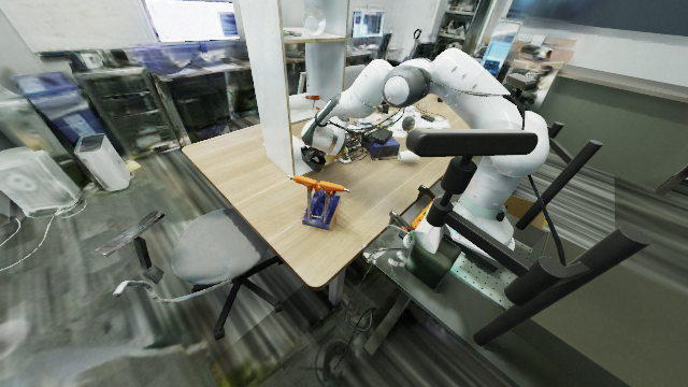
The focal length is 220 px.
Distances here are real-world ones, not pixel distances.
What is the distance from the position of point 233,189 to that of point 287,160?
29.3 cm

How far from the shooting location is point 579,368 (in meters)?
0.51

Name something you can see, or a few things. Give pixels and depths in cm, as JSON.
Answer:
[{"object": "blue case", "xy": [386, 152], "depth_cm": 139.2}]

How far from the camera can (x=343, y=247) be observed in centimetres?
88.4

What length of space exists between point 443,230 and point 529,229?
51.0 centimetres

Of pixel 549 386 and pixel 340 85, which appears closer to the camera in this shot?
pixel 549 386

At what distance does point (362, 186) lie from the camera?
1.18m

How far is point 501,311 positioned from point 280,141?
1.07 m

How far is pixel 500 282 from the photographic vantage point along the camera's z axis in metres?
0.69

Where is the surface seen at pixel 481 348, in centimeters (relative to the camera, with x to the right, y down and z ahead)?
(34.5, 39.1, 56.5)

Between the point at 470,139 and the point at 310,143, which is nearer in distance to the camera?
the point at 470,139

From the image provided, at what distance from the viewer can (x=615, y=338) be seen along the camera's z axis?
523 mm

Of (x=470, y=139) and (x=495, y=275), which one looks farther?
(x=495, y=275)

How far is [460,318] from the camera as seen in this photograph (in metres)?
0.62

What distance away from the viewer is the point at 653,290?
0.62 meters

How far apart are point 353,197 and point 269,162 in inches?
21.05

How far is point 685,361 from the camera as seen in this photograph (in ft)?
1.63

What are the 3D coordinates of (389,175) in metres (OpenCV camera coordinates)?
(0.259, -0.100, 1.271)
